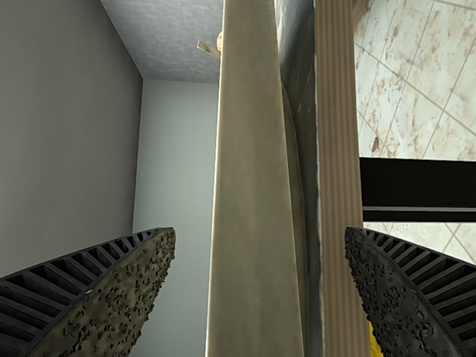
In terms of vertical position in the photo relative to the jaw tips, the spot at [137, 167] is further up.
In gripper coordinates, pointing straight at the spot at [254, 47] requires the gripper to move up.
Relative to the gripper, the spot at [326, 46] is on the right.
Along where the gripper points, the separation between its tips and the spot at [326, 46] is 7.8 centimeters.
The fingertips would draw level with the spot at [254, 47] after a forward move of 3.5 centimeters.
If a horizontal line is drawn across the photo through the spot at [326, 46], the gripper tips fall below it.
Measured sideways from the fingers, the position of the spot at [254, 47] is 0.3 centimeters to the left.
